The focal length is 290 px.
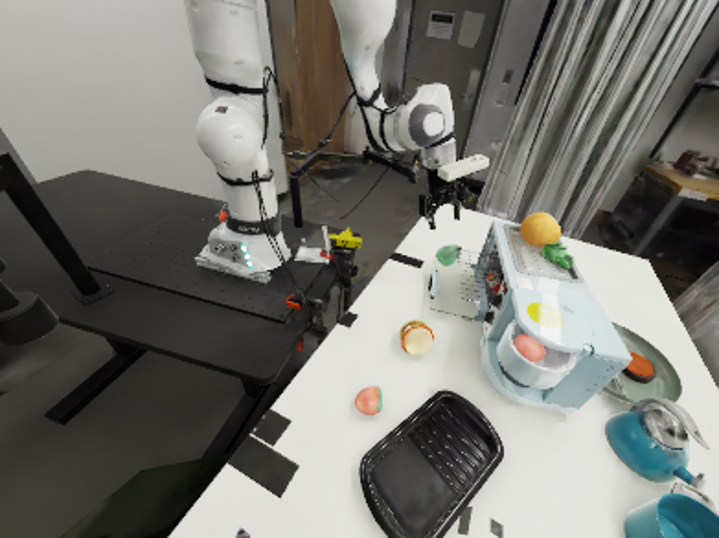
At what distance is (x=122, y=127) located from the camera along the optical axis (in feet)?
5.727

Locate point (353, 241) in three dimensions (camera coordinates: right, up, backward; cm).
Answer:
(-0.5, 9.2, -96.3)

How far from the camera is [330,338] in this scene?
0.700 meters

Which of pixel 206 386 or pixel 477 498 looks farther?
pixel 206 386

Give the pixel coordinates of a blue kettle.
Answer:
[624,432]

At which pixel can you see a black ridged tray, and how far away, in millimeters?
[449,469], 481 millimeters

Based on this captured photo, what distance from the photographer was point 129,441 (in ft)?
4.079

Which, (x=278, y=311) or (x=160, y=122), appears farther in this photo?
(x=160, y=122)

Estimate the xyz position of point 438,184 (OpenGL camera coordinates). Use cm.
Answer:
(21.4, 21.9, -72.3)

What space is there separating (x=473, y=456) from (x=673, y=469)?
341 millimetres

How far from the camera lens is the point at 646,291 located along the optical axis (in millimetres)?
875

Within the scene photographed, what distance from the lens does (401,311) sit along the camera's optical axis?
0.775 metres

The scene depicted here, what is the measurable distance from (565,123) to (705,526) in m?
2.204

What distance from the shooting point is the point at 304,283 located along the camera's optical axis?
2.671ft

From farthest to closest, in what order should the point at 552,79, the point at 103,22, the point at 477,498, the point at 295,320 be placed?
the point at 552,79 > the point at 103,22 > the point at 295,320 > the point at 477,498

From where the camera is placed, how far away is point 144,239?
0.935 meters

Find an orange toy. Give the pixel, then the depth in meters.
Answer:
(545, 235), 0.651 meters

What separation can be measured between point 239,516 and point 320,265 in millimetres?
577

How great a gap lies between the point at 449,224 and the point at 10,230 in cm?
139.8

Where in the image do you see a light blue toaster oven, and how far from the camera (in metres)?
(587, 336), 0.454 metres

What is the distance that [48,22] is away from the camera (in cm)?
140.2
